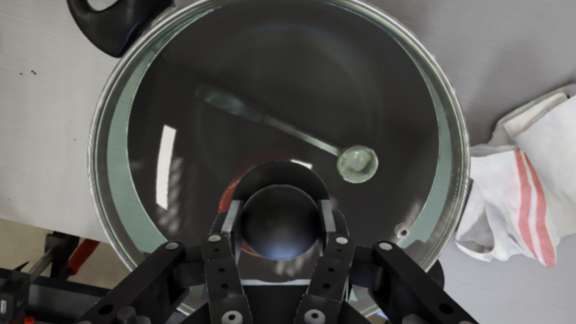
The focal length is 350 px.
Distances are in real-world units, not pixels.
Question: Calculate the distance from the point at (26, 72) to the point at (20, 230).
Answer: ~57.6 inches.

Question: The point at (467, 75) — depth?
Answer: ~13.8 inches.

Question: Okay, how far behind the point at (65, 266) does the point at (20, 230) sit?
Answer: ~39.8 inches.

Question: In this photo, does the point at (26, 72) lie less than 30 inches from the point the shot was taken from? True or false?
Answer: True.

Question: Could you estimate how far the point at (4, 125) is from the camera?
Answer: ~14.5 inches.

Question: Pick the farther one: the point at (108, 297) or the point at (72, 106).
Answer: The point at (72, 106).

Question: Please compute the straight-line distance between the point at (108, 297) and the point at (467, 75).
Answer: ~14.2 inches.

